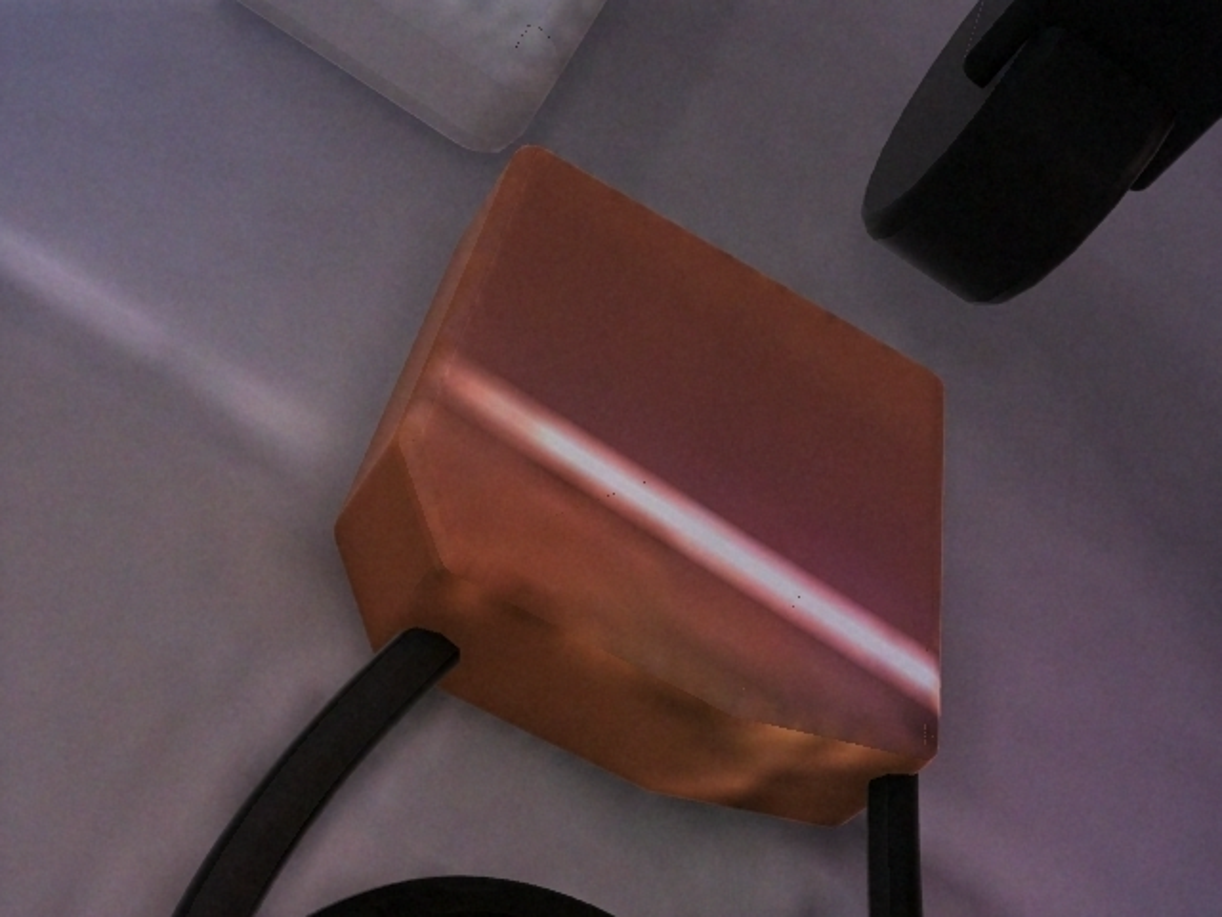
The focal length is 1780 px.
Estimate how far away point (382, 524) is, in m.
0.260
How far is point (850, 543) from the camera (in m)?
0.285
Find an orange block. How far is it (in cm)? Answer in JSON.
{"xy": [648, 604], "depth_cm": 25.9}
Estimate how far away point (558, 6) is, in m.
0.327
